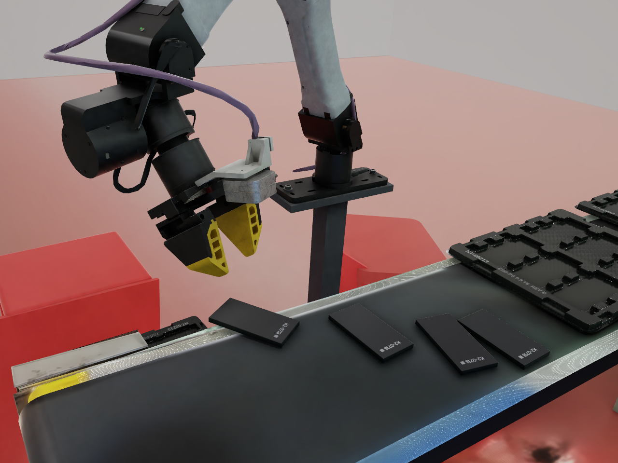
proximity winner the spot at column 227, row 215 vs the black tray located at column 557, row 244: the spot at column 227, row 215
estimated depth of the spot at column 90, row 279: 107.6 cm
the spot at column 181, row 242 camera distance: 56.0 cm
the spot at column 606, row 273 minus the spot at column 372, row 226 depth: -58.2 cm
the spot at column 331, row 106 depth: 79.5 cm
